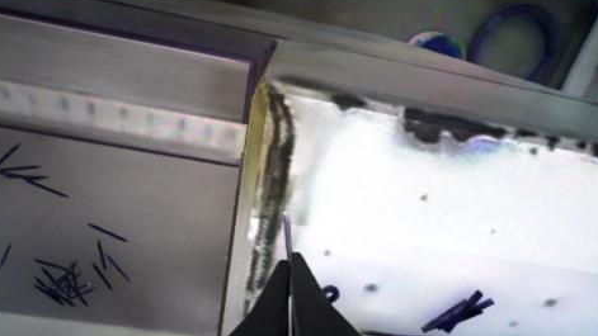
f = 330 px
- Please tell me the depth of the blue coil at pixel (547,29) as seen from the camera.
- The range from the camera to the blue coil at pixel (547,29) is 87.4 cm.
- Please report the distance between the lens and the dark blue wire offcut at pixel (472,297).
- The dark blue wire offcut at pixel (472,297) lies at roughly 12.3 cm from the camera.
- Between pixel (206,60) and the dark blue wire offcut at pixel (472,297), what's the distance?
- Pixel (206,60) and the dark blue wire offcut at pixel (472,297) are 12.7 cm apart.
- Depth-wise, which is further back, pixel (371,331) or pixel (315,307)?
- Of pixel (371,331) and pixel (315,307), the one sitting further away is pixel (371,331).
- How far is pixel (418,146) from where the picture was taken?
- Relative to the camera, pixel (418,146) sits at a depth of 9.9 cm.
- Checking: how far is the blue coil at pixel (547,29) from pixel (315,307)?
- The segment joining the blue coil at pixel (547,29) and pixel (315,307) has a length of 111.0 cm.
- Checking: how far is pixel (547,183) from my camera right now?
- Measured from the camera, pixel (547,183) is 10.5 cm away.
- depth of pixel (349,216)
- The distance from the camera to pixel (349,216) is 11.0 cm.
